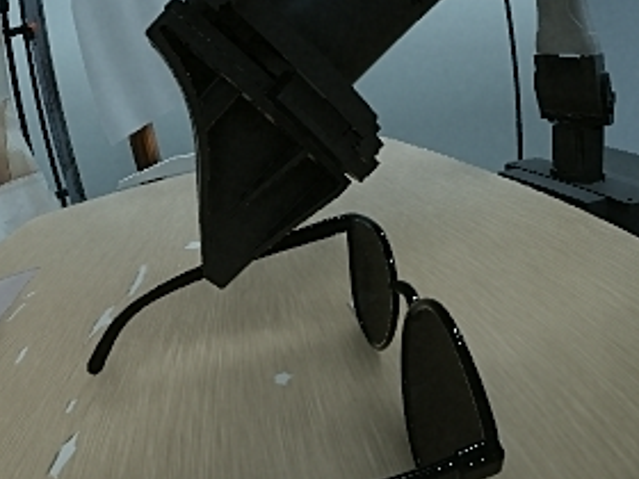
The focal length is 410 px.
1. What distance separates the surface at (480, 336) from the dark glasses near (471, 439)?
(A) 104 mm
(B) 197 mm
(A)
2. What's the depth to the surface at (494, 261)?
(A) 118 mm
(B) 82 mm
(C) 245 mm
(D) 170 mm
(C)
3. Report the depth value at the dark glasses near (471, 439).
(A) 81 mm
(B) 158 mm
(A)
